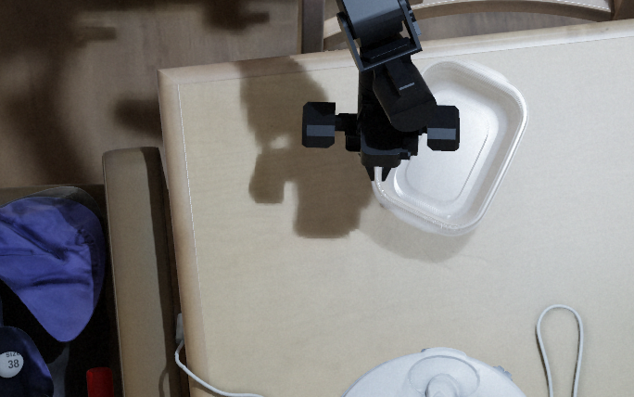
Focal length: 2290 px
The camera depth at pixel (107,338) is 315 cm.
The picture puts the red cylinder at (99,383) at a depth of 300 cm.
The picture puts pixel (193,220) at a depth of 286 cm.
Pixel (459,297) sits 286 cm from the camera.
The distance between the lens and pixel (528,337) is 285 cm.
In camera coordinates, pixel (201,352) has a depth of 284 cm.
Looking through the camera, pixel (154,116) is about 367 cm away.
